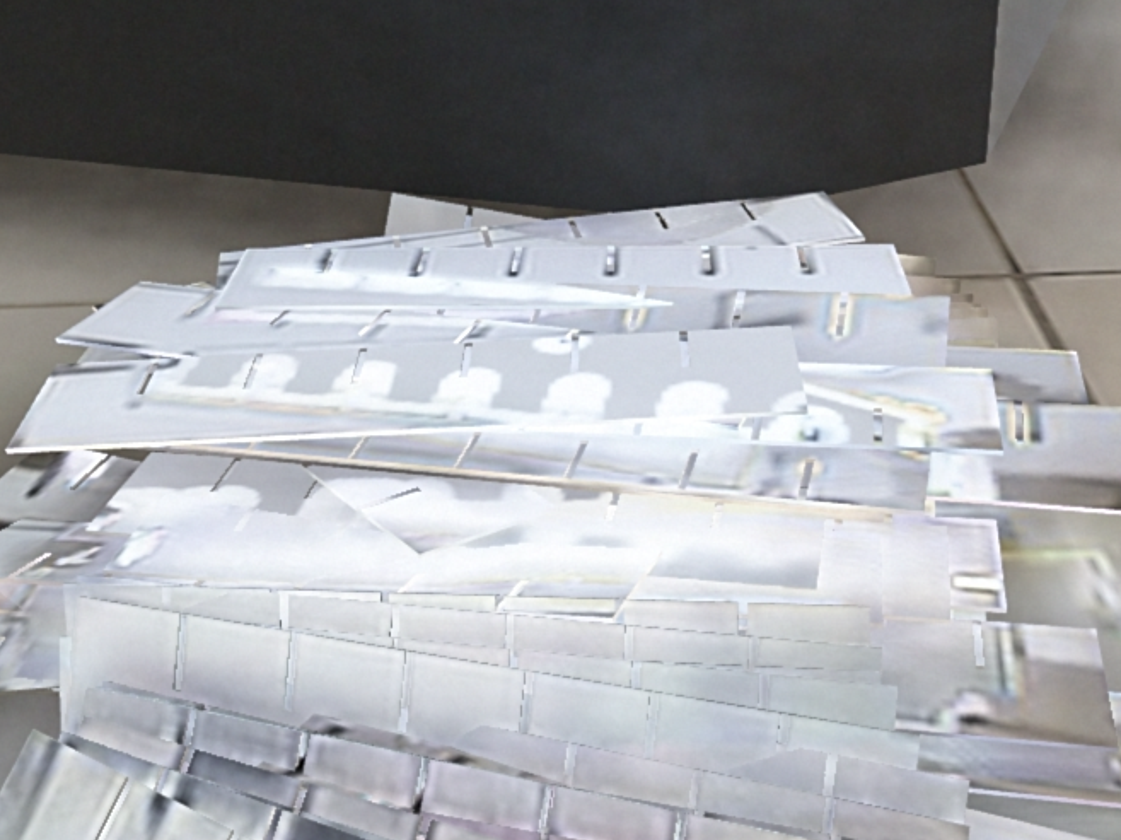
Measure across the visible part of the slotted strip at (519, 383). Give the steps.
Real size: about 13.8 cm
Endpoints: (30, 407), (800, 370)
Apparent size = sqrt((800 - 30)^2 + (407 - 370)^2) = 771 px
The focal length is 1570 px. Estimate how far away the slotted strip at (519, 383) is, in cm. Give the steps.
Distance = focal length * real size / apparent size = 1570 * 13.8 / 771 = 28.1 cm
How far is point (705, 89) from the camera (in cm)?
38.7
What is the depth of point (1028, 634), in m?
0.27
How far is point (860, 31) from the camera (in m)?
0.40
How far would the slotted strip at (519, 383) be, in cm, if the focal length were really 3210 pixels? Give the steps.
Distance = focal length * real size / apparent size = 3210 * 13.8 / 771 = 57.5 cm
